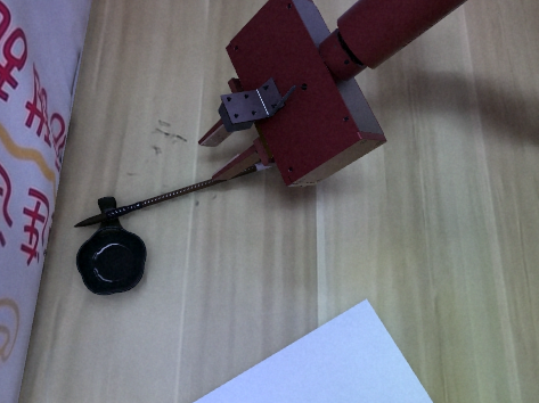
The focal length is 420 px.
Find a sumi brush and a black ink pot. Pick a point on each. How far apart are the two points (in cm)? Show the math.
Sumi brush: pixel (84, 223), depth ≈ 44.0 cm
Black ink pot: pixel (106, 264), depth ≈ 44.1 cm
Offset across the image ≈ 4.8 cm
Depth offset = 44.1 - 44.0 = 0.1 cm
Straight-line distance = √(offset across the image² + depth offset²) = √(4.8² + 0.1²) = 4.8 cm
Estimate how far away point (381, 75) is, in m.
0.526
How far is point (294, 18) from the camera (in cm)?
32.8
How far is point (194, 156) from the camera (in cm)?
48.7
